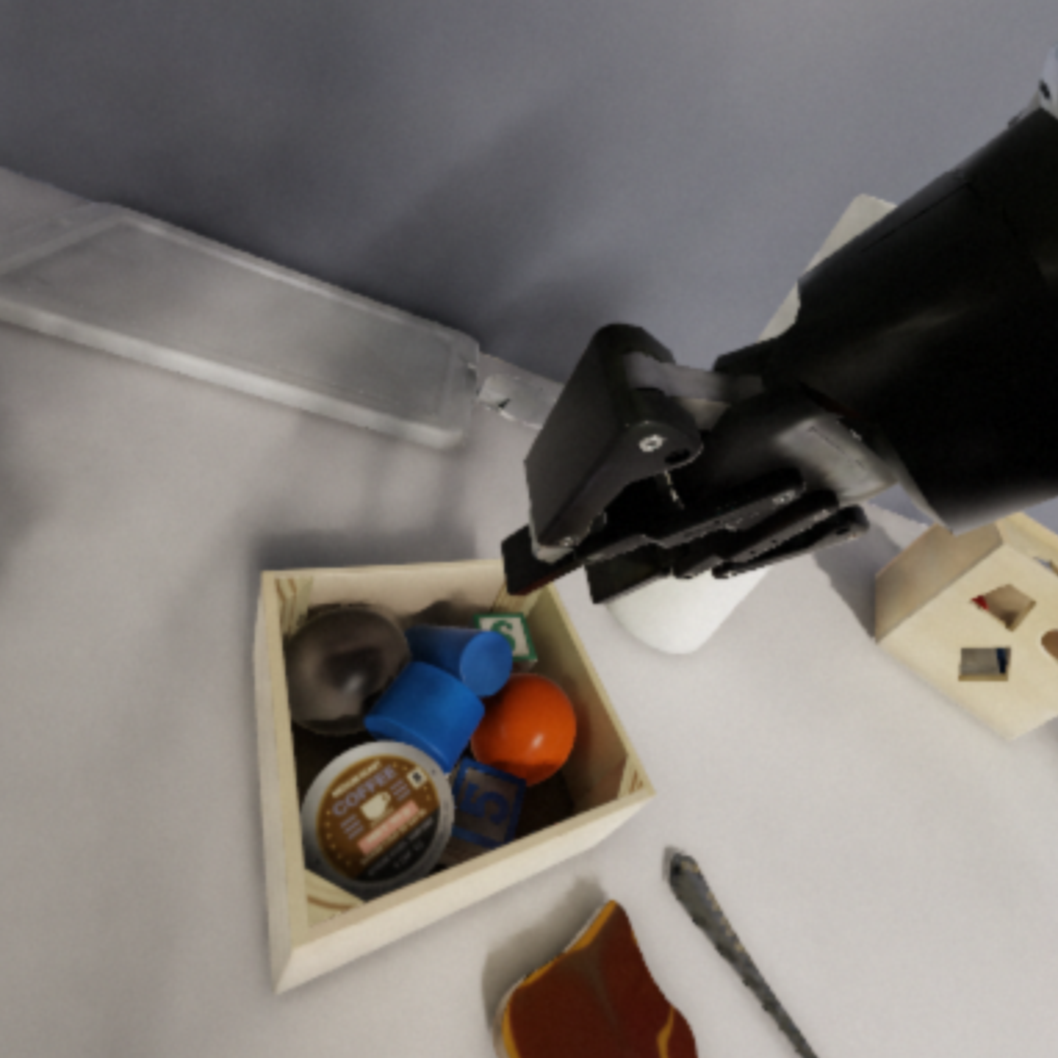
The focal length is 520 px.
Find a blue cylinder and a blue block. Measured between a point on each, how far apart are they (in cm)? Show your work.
Blue cylinder: at (455, 649), depth ≈ 22.8 cm
Blue block: at (433, 707), depth ≈ 20.7 cm
Difference across the image ≈ 1.8 cm
Depth difference = 22.8 - 20.7 = 2.1 cm
Straight-line distance = √(difference across the image² + depth difference²) = √(1.8² + 2.1²) = 2.8 cm
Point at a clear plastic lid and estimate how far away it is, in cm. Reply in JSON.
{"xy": [126, 256], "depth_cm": 41.1}
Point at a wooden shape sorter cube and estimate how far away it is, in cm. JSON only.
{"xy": [1045, 602], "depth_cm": 41.7}
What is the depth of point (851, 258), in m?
0.113
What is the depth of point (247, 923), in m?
0.182
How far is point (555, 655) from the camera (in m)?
0.270
